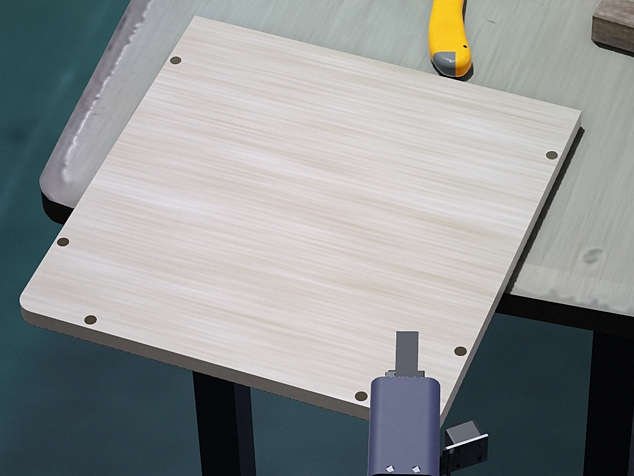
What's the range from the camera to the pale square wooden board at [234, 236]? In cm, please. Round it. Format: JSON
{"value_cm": 214}
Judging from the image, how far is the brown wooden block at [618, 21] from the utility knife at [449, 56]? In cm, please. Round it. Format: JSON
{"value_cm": 15}
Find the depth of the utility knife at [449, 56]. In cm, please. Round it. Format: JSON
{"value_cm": 227}
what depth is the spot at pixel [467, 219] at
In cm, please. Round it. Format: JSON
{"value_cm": 214}
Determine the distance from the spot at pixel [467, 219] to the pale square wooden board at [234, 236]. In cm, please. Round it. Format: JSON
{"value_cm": 19}
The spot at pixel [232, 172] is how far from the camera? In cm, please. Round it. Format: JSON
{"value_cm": 219}
